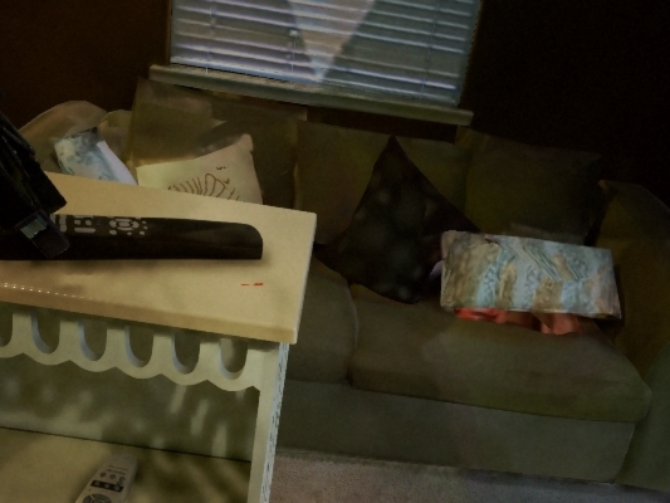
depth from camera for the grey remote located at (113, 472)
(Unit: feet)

2.8 feet

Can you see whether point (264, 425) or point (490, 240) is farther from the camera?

point (490, 240)

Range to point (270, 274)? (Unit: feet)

2.2 feet

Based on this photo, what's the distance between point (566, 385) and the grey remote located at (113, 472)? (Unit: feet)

4.9 feet

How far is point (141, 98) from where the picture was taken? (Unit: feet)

8.2 feet

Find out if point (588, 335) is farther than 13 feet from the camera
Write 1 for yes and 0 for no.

0

